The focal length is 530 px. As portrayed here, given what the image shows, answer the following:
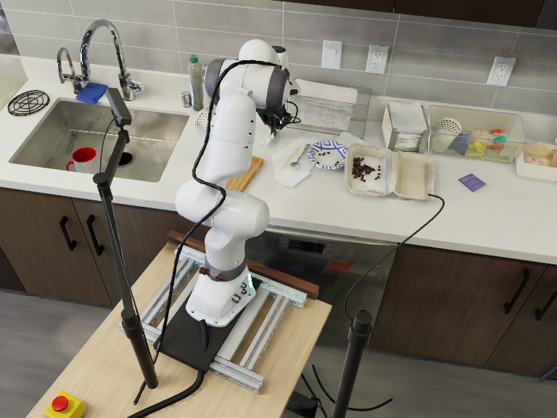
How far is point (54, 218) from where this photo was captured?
6.573 ft

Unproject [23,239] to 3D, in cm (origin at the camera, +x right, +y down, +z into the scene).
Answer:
(-103.2, 12.5, 214.2)

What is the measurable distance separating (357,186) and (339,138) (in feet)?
0.892

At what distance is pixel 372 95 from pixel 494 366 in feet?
4.074

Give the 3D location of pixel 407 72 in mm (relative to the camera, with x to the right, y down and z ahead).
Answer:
(478, -505, 1965)

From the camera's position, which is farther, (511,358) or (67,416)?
(511,358)

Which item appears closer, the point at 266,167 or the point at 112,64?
the point at 266,167

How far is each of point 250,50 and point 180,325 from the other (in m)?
0.790

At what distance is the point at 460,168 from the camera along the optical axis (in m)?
1.933

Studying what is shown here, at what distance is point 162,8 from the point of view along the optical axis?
1944 mm

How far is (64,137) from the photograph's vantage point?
2283mm

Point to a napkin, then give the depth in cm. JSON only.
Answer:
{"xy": [270, 143], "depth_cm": 201.0}

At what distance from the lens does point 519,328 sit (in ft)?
6.577

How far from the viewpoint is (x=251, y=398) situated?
143.3cm

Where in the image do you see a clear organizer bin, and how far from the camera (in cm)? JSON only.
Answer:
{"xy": [464, 146], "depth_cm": 192.0}

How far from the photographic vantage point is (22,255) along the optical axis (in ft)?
7.320

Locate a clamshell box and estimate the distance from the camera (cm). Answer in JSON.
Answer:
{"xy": [410, 168], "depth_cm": 191.9}

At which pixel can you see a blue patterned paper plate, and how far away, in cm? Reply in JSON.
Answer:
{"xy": [326, 162], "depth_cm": 193.9}

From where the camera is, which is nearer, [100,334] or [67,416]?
[67,416]

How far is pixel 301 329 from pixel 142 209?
71.9cm

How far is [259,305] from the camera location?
1.596 m
